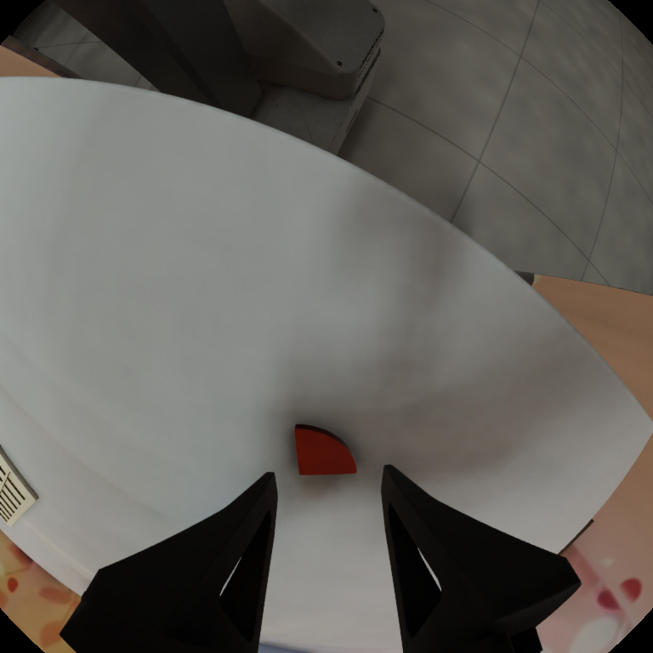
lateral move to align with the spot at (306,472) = Left 0.4 inches
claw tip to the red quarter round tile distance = 0.6 inches
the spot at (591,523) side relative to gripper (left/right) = Right
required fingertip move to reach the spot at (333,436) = Right 0.1 inches; up 0.4 inches; forward 0.6 inches
